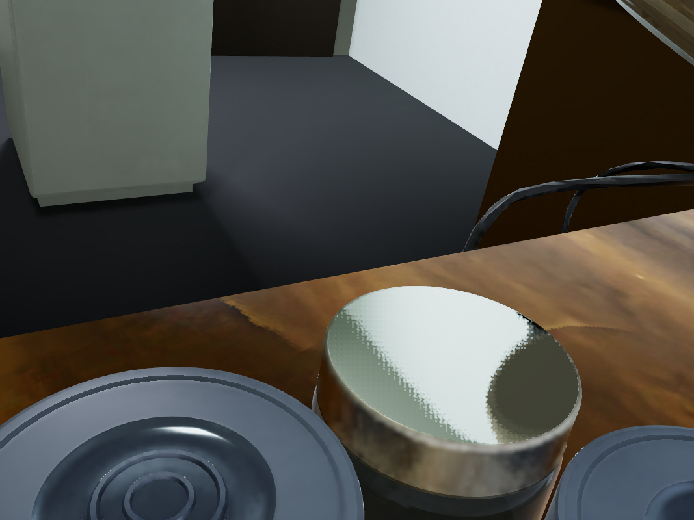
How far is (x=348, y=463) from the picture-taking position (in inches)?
5.42

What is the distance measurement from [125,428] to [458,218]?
1.95m

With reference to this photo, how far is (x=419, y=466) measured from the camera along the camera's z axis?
0.15 m

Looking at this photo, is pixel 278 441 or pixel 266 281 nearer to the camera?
pixel 278 441

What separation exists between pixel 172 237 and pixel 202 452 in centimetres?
161.2

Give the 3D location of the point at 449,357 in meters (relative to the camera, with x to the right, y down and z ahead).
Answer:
(0.028, 0.026, 0.176)

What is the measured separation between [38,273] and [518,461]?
1.52 metres

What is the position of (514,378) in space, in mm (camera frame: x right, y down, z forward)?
(44, 31, 170)

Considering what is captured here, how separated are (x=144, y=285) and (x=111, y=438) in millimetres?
1424

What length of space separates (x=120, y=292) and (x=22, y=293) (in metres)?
0.20

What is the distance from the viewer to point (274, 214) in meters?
1.88

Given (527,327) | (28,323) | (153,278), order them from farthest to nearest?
(153,278)
(28,323)
(527,327)

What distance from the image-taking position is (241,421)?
146 millimetres

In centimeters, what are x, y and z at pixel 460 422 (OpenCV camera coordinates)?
(2.7, 3.9, 15.3)

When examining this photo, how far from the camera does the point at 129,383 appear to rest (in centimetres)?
15.2

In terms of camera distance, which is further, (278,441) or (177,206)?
(177,206)

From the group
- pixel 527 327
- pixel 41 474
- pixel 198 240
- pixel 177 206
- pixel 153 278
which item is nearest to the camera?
pixel 41 474

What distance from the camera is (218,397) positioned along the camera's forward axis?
0.15 m

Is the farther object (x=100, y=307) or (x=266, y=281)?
(x=266, y=281)

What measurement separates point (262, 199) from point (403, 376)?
71.30 inches

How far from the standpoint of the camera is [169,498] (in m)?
0.13

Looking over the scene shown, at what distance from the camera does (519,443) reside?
0.15m

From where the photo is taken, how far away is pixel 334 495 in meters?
0.13
